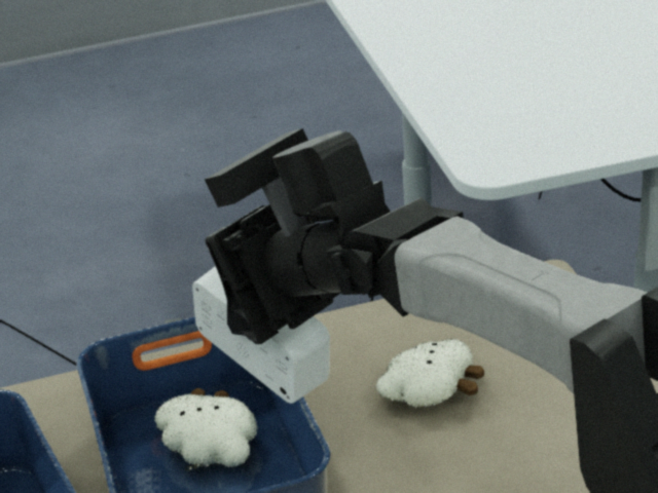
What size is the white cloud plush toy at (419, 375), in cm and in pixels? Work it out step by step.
Actual size ≈ 10.5 cm
Edges: (376, 387), (471, 362)
Size in the image = √((471 - 376)² + (387 - 362)²) = 98 px
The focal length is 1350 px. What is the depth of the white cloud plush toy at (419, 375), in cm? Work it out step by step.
Depth = focal length · actual size / size in the image = 1350 · 10.5 / 98 = 144.6 cm
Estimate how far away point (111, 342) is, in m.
1.388
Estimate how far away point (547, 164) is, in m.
2.084
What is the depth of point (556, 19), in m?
2.531
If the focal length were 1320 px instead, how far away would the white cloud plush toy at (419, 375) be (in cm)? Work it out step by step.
Depth = focal length · actual size / size in the image = 1320 · 10.5 / 98 = 141.4 cm
